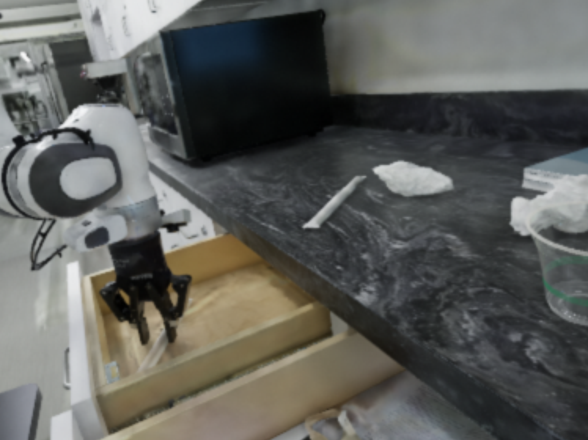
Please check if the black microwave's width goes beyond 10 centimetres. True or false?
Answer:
true
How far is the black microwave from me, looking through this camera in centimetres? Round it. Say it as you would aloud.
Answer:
one hundred eighteen centimetres
